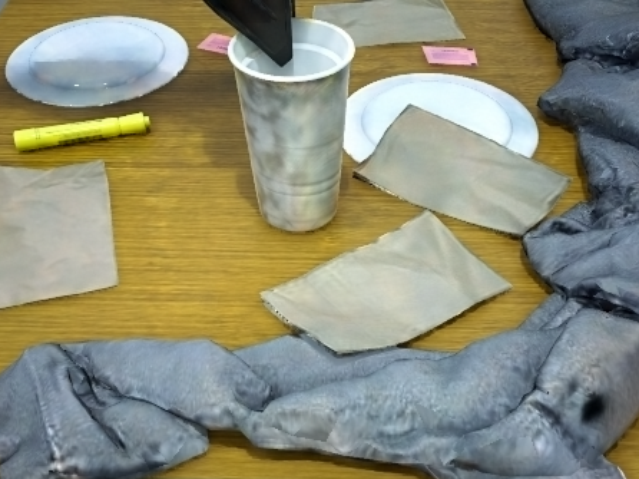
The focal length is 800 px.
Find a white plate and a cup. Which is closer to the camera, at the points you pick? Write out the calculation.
White plate: at (40, 73), depth ≈ 80.6 cm
Cup: at (297, 187), depth ≈ 60.4 cm
Comparison: 60.4 < 80.6
Closer: cup
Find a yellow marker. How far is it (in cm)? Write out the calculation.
Pixel: (30, 141)
Opposite edges: (14, 141), (120, 126)
Size in pixels = √((120 - 14)² + (141 - 126)²) = 107 px
True size ≈ 9.3 cm
Depth = focal length · true size / size in pixels = 800 · 9.3 / 107 = 69.5 cm
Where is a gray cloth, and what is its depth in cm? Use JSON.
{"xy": [119, 406], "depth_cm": 49.1}
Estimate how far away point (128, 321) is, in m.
0.573
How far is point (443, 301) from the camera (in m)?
0.581
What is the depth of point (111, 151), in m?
0.726
